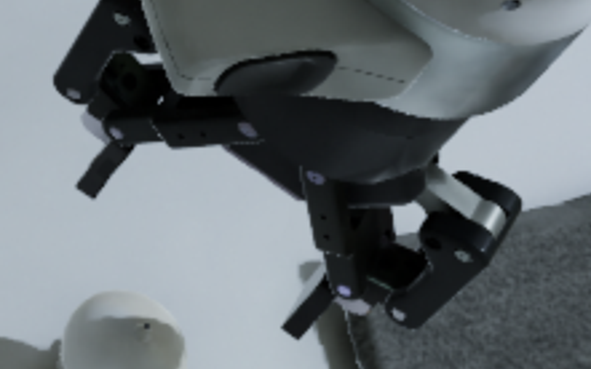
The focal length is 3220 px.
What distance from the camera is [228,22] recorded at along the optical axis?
0.84 meters

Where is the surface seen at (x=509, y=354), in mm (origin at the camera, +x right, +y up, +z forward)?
(78, -62, 1176)

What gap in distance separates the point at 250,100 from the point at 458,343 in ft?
0.88

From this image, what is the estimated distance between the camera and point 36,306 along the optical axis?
113.0 cm

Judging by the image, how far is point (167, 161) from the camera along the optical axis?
46.11 inches

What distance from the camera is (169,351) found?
1.07 meters

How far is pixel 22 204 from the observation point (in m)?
1.14

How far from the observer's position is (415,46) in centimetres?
85.0

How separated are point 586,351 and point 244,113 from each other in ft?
0.98

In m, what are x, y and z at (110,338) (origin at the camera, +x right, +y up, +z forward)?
(-0.061, -0.051, 1.067)

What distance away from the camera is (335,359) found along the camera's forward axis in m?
1.16

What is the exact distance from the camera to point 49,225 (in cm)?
114.4

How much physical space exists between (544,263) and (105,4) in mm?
298

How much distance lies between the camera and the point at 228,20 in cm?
84.4

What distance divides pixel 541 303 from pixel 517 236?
1.12 inches

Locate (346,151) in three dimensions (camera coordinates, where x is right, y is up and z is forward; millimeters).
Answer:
(14, 10, 915)
